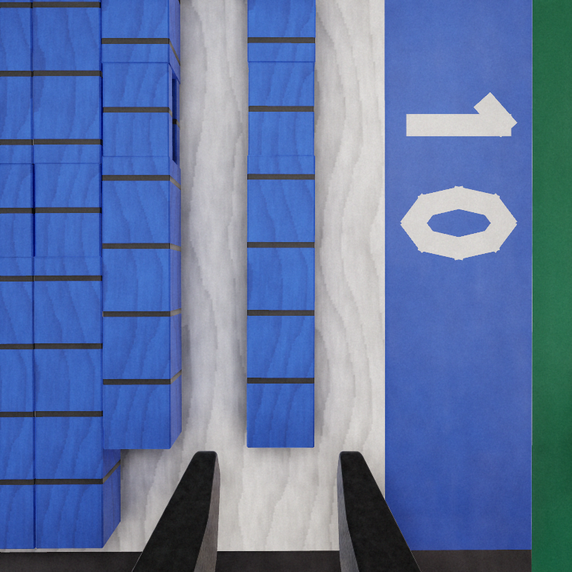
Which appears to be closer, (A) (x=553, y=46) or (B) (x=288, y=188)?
(B) (x=288, y=188)

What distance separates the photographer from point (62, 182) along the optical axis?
0.125m

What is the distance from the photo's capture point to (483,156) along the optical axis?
0.139 metres

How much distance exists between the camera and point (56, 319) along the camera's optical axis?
0.125 m

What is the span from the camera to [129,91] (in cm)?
12.5

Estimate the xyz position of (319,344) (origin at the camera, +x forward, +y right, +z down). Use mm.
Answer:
(139, 8, 13)

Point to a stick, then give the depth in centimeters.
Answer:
(275, 115), 12.5 centimeters

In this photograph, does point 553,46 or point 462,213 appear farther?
point 553,46

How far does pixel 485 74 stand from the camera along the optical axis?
0.456ft

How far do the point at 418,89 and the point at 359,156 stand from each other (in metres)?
0.020

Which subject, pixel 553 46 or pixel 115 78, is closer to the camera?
pixel 115 78

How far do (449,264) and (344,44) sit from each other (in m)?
0.056

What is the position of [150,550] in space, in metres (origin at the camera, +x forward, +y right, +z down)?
(0.097, -0.022, 0.042)

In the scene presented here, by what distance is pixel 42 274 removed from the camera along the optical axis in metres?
0.125

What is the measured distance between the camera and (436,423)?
140 millimetres

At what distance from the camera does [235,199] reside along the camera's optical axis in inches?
5.47

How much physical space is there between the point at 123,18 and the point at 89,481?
0.096m

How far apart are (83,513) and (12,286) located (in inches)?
1.93
